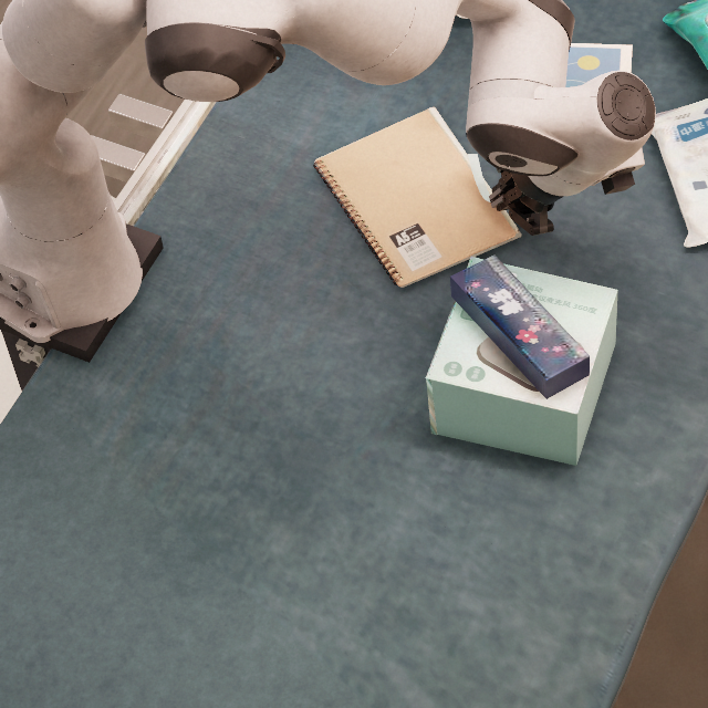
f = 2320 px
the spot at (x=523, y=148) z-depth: 2.27 meters.
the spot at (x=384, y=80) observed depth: 2.12 meters.
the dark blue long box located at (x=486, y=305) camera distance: 2.38 meters.
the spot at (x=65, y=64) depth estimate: 2.12 meters.
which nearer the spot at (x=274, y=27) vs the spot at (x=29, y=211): The spot at (x=274, y=27).
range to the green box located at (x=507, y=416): 2.38 meters.
